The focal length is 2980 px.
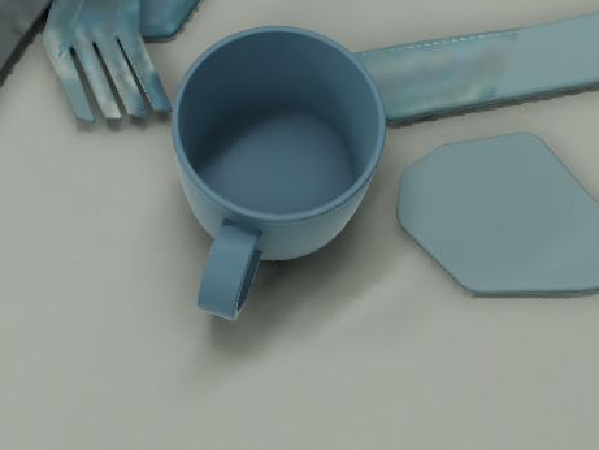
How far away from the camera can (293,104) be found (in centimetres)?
83.0

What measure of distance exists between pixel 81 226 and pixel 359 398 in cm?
9.0

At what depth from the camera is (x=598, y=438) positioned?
80.1 centimetres

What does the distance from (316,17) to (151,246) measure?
0.277 ft

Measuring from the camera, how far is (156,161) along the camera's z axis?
0.83m

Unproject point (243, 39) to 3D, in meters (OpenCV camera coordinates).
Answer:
(-0.015, -0.050, 0.797)

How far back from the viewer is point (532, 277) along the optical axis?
0.81 m

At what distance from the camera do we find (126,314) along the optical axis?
808 millimetres

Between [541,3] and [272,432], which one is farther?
[541,3]

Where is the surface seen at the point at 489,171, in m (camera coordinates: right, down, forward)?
(0.053, -0.015, 0.826)

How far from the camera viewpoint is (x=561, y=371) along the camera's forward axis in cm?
80.8

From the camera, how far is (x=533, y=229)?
82.0 cm

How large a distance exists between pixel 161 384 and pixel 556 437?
0.11 meters

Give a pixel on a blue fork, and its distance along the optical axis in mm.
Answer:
(109,11), 837 mm

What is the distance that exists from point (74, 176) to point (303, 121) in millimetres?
65

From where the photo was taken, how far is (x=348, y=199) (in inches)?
30.68

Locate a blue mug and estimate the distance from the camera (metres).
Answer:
(293, 159), 0.825 metres
